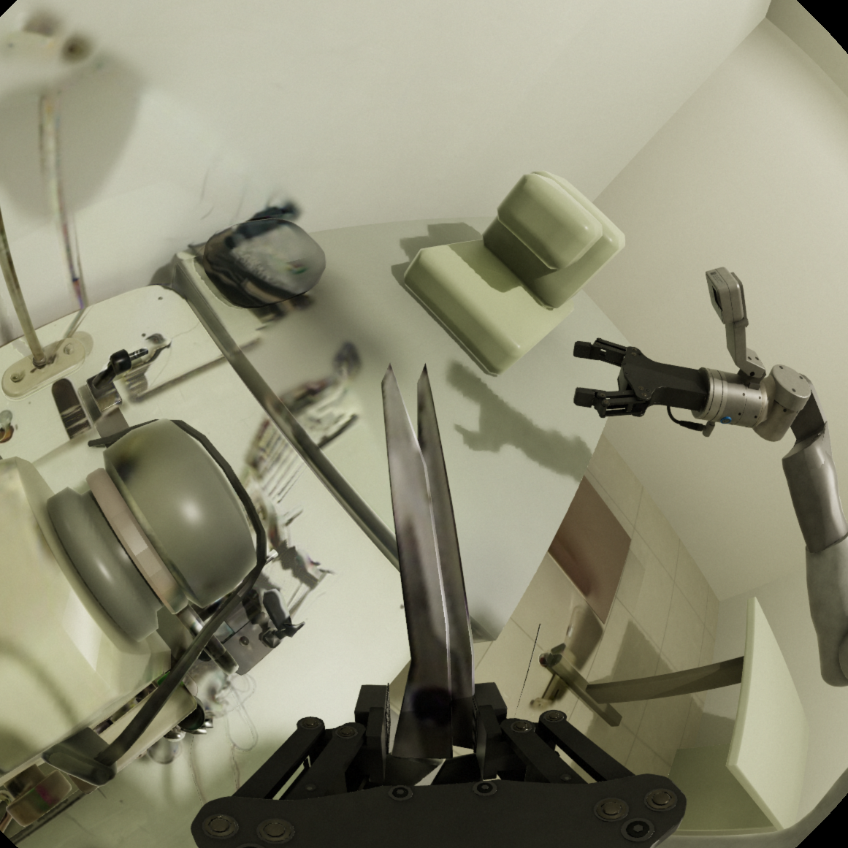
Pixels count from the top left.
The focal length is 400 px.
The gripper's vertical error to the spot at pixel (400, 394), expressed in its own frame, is 11 centimeters up.
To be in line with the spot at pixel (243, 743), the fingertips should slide 14 centimeters to the left.
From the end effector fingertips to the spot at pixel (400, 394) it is 11 centimeters.
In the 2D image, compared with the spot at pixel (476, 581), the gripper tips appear lower.
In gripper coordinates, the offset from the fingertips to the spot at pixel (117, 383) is 30 centimeters to the left, 16 centimeters up and 20 centimeters forward.
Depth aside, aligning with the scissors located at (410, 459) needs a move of 1 centimeter to the left and 8 centimeters up.
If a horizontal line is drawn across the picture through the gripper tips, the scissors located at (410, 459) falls above it.
